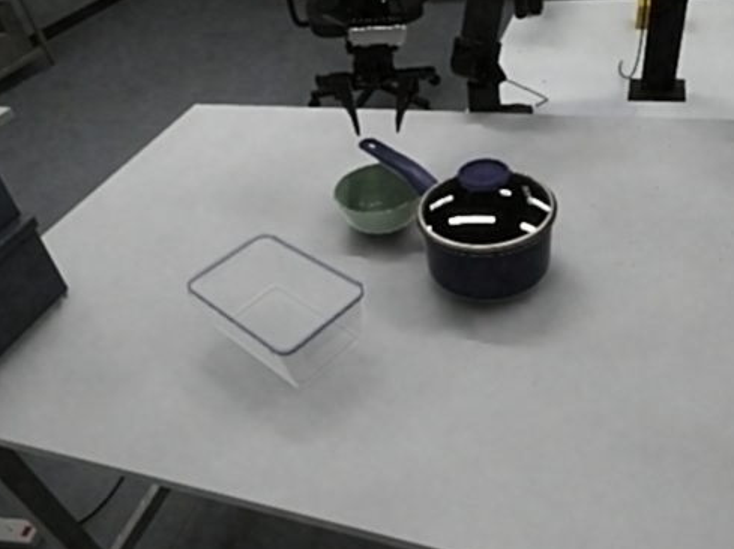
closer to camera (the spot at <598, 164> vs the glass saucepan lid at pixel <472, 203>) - The glass saucepan lid at pixel <472, 203>
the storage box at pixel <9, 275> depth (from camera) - 83.1 centimeters
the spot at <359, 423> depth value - 66.7 centimeters
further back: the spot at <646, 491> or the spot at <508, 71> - The spot at <508, 71>
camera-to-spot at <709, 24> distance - 133.6 centimeters
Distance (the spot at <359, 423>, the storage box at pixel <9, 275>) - 50.5 centimeters
